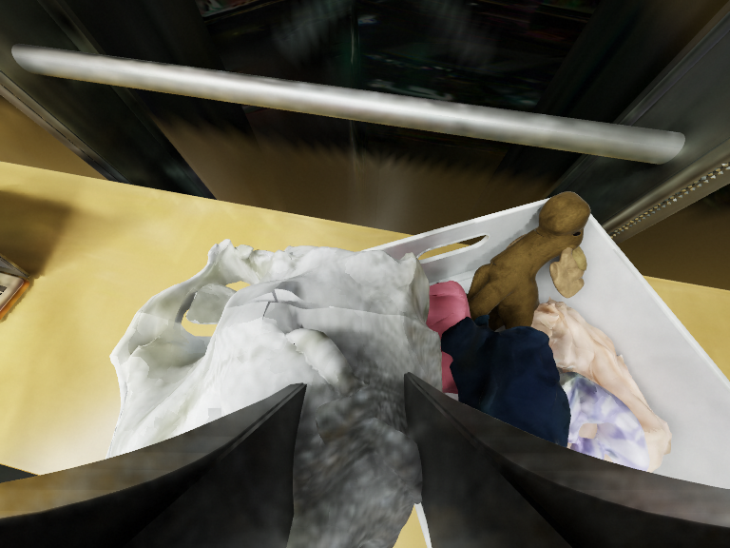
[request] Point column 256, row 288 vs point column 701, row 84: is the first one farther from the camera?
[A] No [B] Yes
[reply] A
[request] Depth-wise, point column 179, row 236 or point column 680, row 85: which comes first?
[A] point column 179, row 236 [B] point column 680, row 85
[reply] B
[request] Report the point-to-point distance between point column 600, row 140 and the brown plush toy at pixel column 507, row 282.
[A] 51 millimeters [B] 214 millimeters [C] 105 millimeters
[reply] B
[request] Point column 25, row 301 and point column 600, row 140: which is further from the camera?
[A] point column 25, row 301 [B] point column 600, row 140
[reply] A
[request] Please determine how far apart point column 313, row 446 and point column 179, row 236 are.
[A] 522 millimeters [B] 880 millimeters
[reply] A
